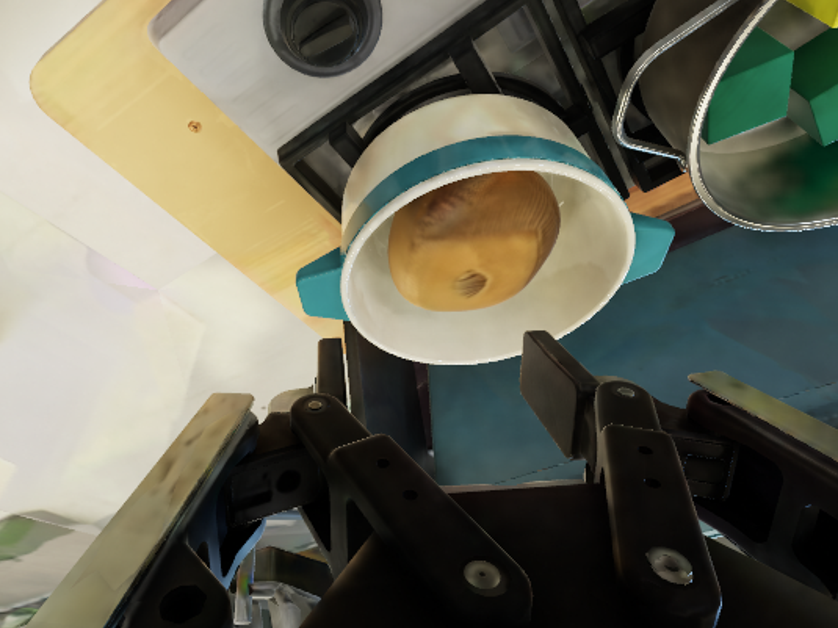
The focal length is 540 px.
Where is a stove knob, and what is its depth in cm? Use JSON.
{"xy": [339, 30], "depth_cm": 21.0}
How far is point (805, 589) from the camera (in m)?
0.08
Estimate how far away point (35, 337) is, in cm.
129.2
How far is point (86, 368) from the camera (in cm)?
139.9
